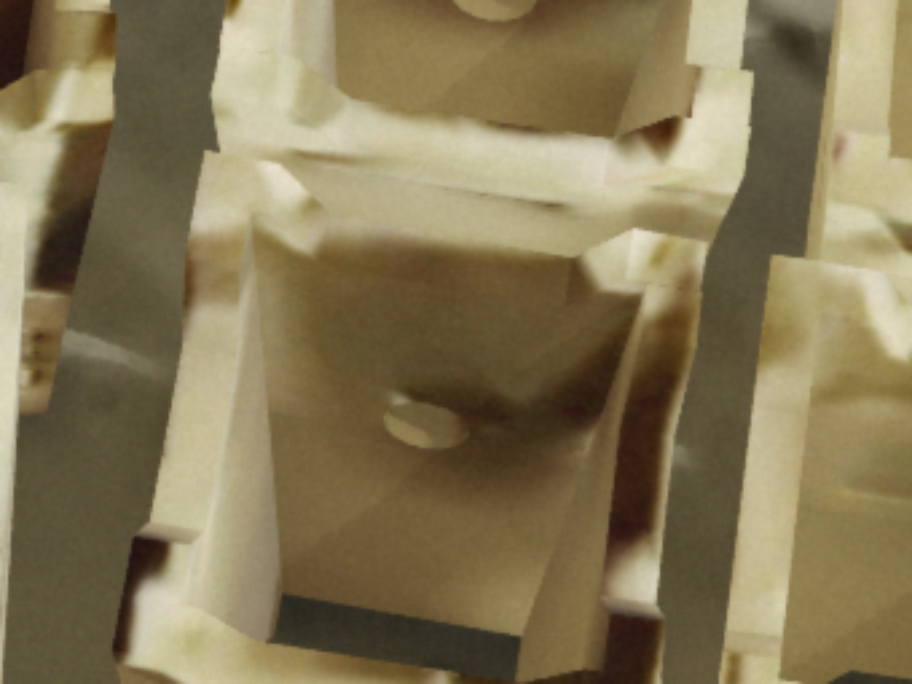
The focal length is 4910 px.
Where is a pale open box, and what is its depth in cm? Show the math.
Pixel: (468, 358)
Opposite edges: (169, 417), (664, 508)
Size in the image = √((664 - 169)² + (508 - 417)²) = 503 px
True size ≈ 8.5 cm
Distance from the camera = focal length · true size / size in the image = 4910 · 8.5 / 503 = 83.0 cm
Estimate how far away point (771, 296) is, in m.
0.834
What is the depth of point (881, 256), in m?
0.864
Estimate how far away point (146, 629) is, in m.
0.797
